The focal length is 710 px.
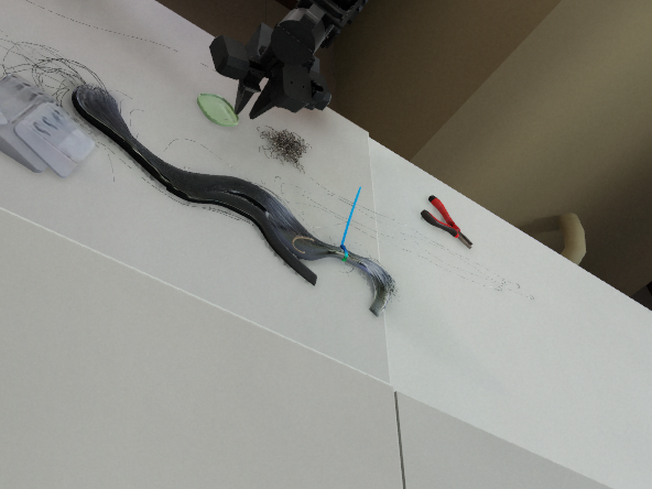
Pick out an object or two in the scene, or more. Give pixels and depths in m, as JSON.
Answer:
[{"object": "translucent lid", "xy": [45, 140], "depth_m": 0.797}, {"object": "green shallow dish", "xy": [216, 107], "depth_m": 1.082}, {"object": "translucent plastic box", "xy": [10, 93], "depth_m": 0.805}]

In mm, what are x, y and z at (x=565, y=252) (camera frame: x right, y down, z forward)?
(815, 28, 2405)

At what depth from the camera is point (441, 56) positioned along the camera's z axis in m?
2.456

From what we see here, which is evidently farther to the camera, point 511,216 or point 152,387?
point 511,216

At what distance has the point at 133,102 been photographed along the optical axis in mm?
967

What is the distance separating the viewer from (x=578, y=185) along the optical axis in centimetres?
239.8

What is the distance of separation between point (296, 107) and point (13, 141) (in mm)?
366

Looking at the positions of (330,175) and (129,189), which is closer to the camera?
(129,189)

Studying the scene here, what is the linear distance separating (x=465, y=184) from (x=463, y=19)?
0.581 m

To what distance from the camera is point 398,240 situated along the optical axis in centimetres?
117.7

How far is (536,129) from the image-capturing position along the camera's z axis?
7.358ft

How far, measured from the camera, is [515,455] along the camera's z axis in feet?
3.199

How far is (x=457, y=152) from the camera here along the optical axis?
2297 millimetres

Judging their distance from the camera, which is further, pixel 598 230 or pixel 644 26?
pixel 598 230

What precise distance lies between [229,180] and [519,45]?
137.2 cm

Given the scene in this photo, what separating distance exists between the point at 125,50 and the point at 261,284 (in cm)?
42.6

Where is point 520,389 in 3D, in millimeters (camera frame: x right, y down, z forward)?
(304, 226, 1110)

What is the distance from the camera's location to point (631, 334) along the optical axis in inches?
60.10
